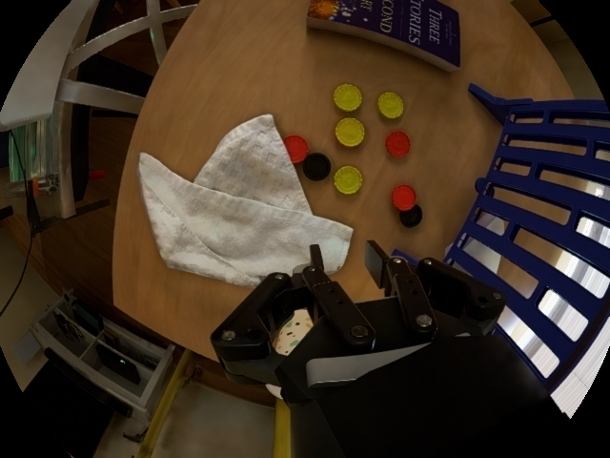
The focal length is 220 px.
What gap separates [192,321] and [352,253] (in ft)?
0.904

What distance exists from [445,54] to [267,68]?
0.701 ft

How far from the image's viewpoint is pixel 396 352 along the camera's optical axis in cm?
6.1

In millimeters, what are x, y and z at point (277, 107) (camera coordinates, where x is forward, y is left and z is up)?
(223, 30, 134)

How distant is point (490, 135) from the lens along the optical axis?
22.8cm

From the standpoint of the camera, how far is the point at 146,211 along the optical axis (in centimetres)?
25.4

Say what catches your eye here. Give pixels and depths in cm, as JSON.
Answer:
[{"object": "white cloth", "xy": [218, 218], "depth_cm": 25.6}, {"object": "red circle", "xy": [294, 143], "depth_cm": 23.3}, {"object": "blue upright game board", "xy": [504, 213], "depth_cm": 16.5}, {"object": "yellow circle", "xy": [346, 131], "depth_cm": 22.4}]

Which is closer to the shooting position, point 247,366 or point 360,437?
point 360,437

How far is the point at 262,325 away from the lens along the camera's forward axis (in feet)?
0.266

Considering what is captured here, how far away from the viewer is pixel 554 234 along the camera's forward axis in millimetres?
102

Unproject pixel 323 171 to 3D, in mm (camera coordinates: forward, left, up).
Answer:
(244, -21, 64)

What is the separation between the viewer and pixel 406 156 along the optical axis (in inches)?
9.52

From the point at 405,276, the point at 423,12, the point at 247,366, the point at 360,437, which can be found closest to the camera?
the point at 360,437

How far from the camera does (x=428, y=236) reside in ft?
0.905

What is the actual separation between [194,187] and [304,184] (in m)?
0.132

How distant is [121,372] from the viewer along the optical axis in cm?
101.8

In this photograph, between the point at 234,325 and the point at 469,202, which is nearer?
the point at 234,325

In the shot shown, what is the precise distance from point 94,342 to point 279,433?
1.524 metres
